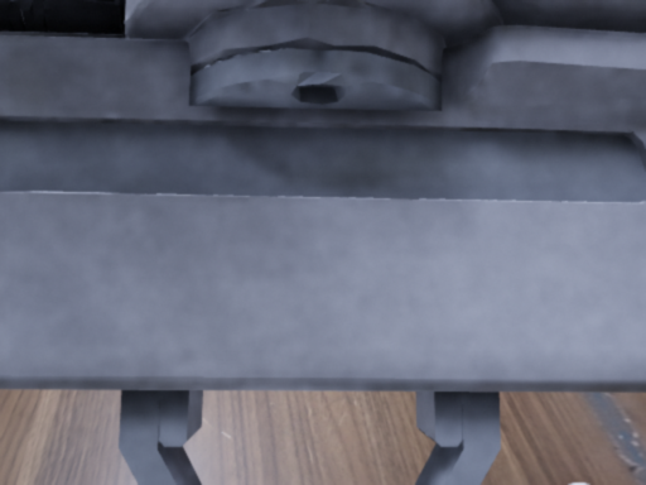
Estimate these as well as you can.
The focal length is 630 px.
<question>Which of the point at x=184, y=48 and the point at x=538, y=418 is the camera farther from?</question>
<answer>the point at x=538, y=418</answer>
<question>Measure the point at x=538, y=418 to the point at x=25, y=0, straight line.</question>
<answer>372 millimetres</answer>
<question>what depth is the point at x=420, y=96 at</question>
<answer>128 millimetres</answer>
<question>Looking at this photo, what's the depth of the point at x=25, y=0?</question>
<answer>147 millimetres</answer>
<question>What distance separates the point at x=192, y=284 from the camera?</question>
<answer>126 millimetres</answer>
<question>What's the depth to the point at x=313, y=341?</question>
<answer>125 millimetres</answer>
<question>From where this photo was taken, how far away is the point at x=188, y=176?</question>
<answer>132 millimetres</answer>
